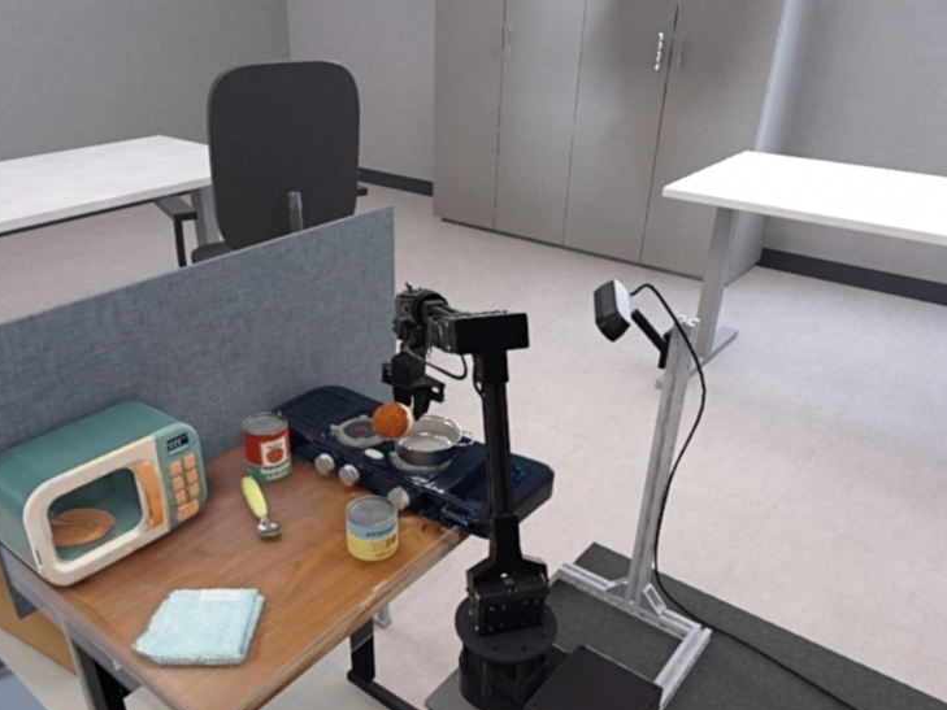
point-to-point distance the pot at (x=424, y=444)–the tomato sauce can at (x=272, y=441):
8.6 inches.
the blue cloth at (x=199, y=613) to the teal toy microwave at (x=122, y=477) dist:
8.0 inches.
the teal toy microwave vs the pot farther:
The pot.
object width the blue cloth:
4.8 inches.
